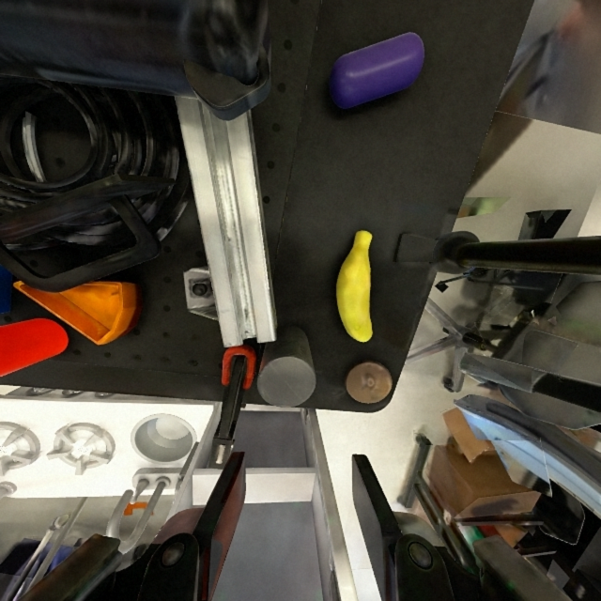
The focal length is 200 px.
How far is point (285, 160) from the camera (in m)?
0.160
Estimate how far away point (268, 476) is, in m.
0.387
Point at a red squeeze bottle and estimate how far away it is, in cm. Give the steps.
Pixel: (48, 339)
Edges: (20, 322), (36, 362)
Apparent size = sqrt((36 - 20)^2 + (362 - 322)^2) = 43 px
Actual size: about 3.3 cm
Depth = focal length * actual size / apparent size = 200 * 3.3 / 43 = 15.3 cm
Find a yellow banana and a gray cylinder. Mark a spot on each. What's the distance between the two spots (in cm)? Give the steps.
Yellow banana: at (350, 303), depth: about 17.5 cm
Gray cylinder: at (286, 377), depth: about 14.7 cm
Offset in the image plane: about 7.6 cm
Depth offset = 17.5 - 14.7 = 2.8 cm
Distance = sqrt(offset in the image plane^2 + depth offset^2) = sqrt(7.6^2 + 2.8^2) = 8.1 cm
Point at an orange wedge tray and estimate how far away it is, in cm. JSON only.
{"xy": [87, 309], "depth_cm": 16.6}
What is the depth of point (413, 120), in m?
0.172
